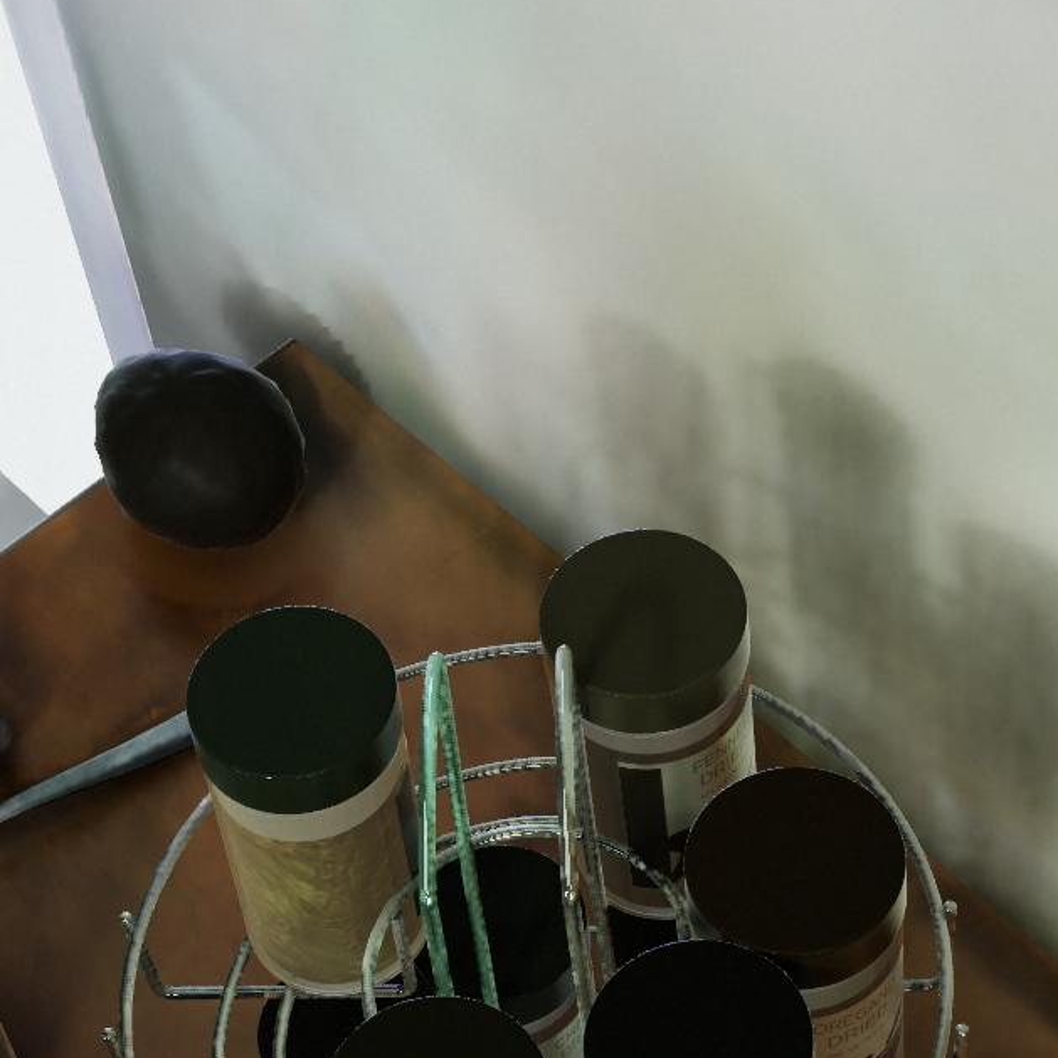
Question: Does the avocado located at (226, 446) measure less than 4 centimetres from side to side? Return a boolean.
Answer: false

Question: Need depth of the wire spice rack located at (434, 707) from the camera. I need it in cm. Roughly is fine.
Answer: 64 centimetres

